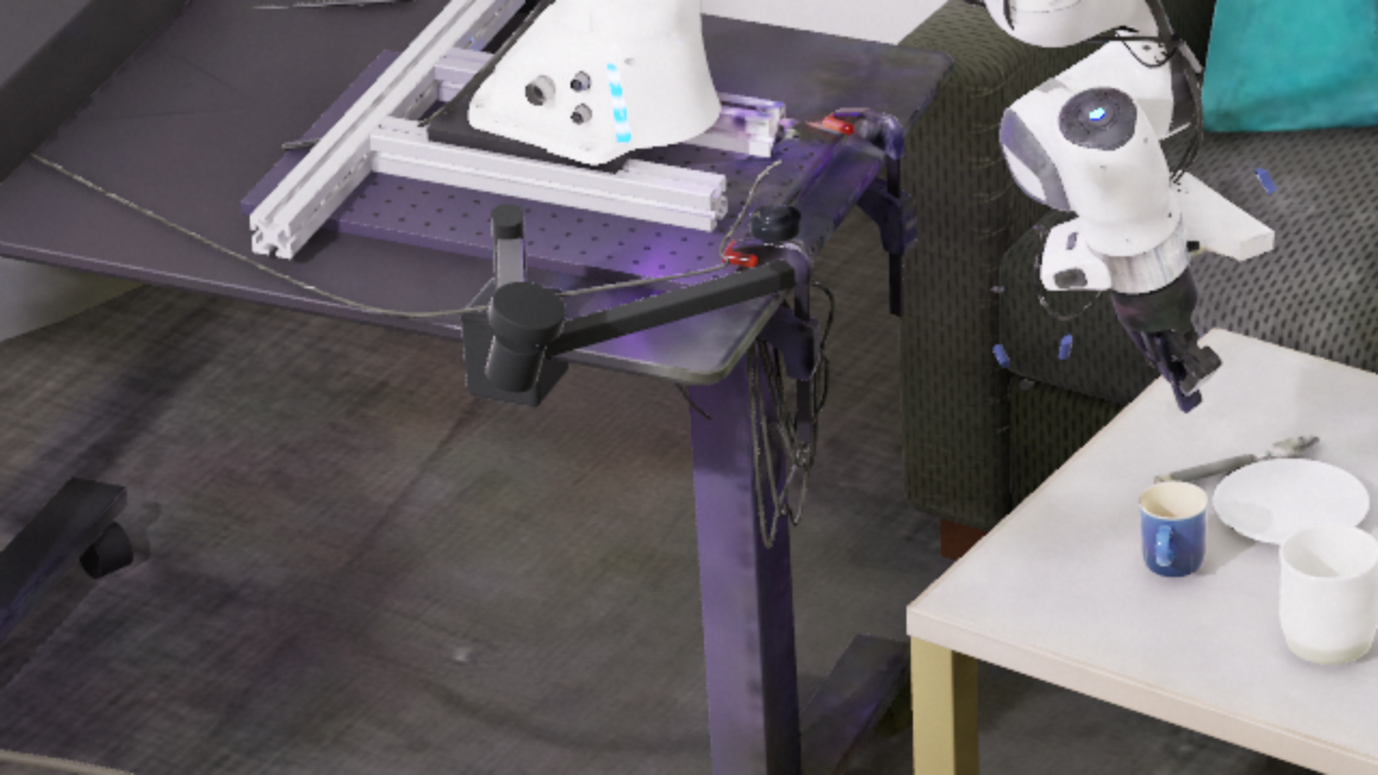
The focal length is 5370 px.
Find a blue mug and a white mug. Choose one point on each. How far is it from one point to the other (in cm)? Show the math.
Blue mug: at (1168, 504), depth ~ 480.9 cm
White mug: at (1323, 586), depth ~ 461.0 cm
Offset in the image plane ~ 13.3 cm
Depth offset = 480.9 - 461.0 = 19.9 cm
Straight-line distance = sqrt(offset in the image plane**2 + depth offset**2) = sqrt(13.3**2 + 19.9**2) = 23.9 cm
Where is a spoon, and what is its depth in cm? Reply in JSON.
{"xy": [1211, 470], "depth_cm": 492.3}
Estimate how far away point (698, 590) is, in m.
5.61
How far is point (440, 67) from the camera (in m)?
4.92
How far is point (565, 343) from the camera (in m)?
4.25
